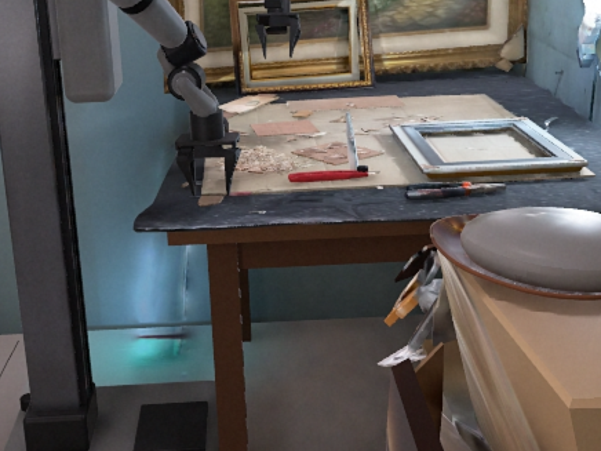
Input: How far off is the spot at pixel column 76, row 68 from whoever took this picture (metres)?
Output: 1.72 m
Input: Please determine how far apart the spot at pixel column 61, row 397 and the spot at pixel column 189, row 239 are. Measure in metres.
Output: 0.62 m
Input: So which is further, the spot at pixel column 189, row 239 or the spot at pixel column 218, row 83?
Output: The spot at pixel column 218, row 83
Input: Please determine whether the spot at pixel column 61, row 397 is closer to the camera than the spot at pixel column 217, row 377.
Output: No
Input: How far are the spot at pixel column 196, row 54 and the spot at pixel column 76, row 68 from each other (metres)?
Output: 0.29 m
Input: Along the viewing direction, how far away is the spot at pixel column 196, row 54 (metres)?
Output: 1.54 m
